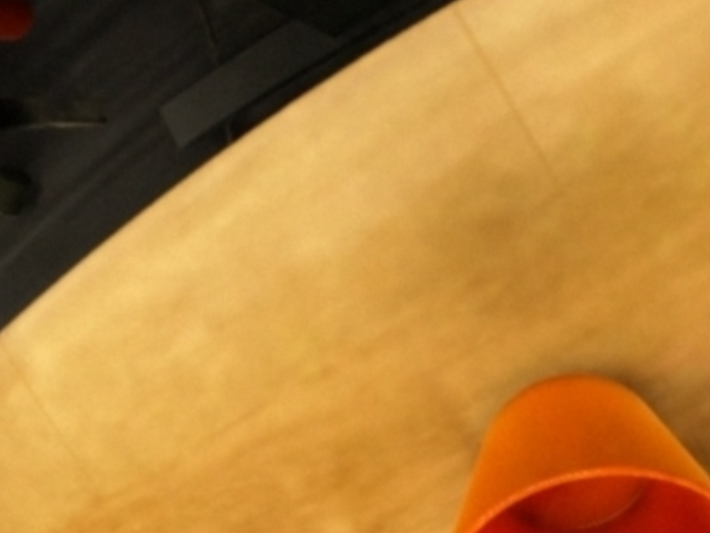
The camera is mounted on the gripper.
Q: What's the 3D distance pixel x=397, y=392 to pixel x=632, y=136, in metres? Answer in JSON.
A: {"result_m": 0.11}
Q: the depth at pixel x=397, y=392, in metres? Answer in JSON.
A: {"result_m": 0.23}
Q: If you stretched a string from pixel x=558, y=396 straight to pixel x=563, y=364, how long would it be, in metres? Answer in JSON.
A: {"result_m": 0.03}
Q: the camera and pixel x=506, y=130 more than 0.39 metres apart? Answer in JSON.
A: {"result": false}
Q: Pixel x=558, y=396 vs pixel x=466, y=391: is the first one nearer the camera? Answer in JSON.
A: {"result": true}
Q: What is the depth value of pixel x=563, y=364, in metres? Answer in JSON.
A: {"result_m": 0.21}
